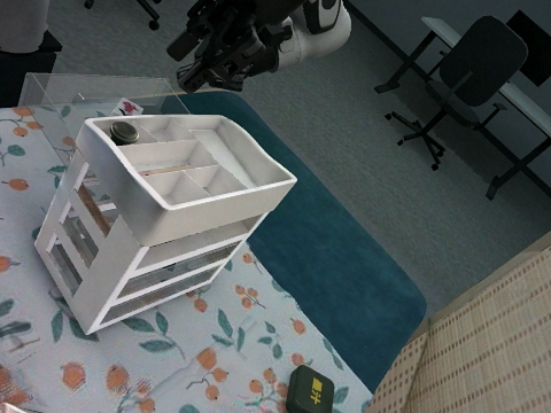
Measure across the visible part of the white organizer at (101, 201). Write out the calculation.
Real span: about 32.8 cm
Edge pixels: (107, 75), (197, 287)
Span in the image = sqrt((197 - 107)^2 + (287 - 75)^2) = 230 px
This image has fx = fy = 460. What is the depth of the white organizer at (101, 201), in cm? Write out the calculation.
Depth = focal length * real span / span in the image = 460 * 32.8 / 230 = 65.6 cm
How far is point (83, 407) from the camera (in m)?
0.518
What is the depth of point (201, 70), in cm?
51.2
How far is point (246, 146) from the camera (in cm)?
63.7
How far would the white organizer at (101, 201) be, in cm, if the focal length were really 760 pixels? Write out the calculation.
Depth = focal length * real span / span in the image = 760 * 32.8 / 230 = 108.4 cm
